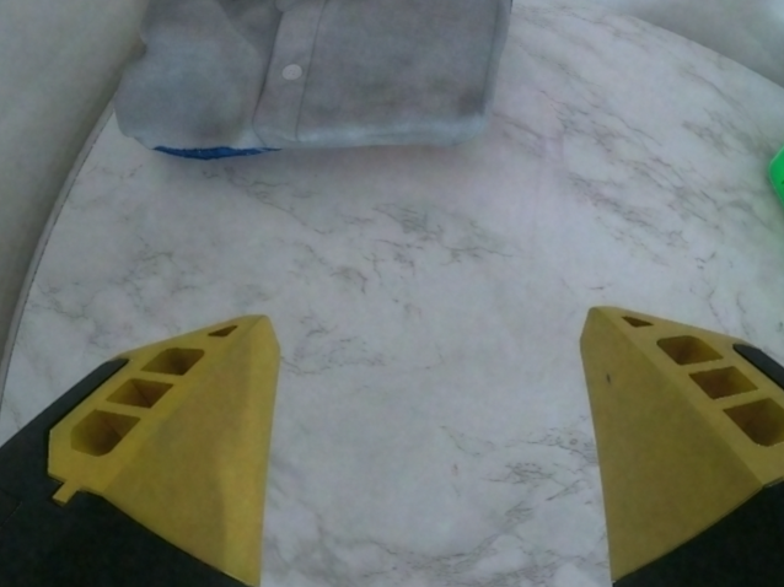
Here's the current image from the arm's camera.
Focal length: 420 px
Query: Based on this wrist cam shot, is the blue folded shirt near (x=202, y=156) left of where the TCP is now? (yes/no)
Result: yes
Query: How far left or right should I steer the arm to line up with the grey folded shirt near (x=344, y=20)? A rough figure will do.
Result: left 0.05 meters
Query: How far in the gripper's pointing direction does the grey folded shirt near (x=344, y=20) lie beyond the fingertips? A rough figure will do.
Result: 0.18 meters
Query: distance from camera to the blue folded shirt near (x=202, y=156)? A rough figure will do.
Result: 0.25 meters
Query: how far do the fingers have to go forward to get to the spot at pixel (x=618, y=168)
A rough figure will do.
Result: 0.23 meters
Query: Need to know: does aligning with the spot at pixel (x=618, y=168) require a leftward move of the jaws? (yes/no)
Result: no
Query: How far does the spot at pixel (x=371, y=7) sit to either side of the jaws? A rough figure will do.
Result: left 0.03 meters
